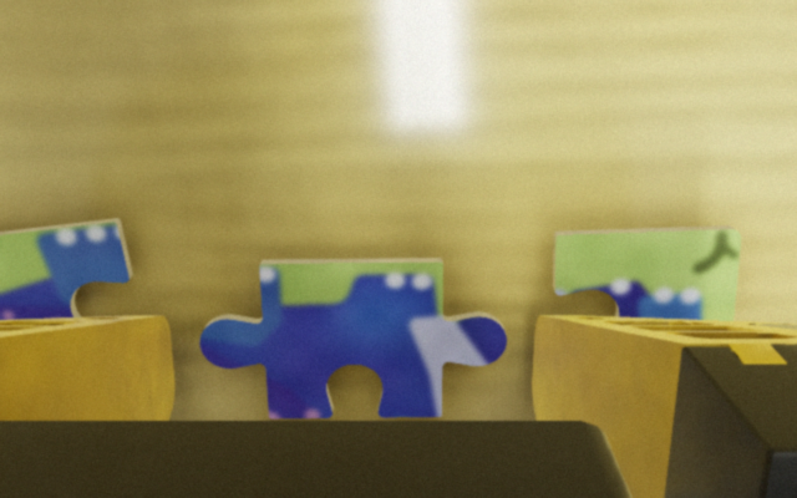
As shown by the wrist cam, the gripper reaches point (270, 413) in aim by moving down.
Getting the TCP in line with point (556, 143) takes 3 cm right and 3 cm up.
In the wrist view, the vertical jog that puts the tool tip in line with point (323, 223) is 2 cm up.
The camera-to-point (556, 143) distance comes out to 14 cm.
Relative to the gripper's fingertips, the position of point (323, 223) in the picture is higher.
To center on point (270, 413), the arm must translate left.
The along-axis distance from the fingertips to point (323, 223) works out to 1 cm.
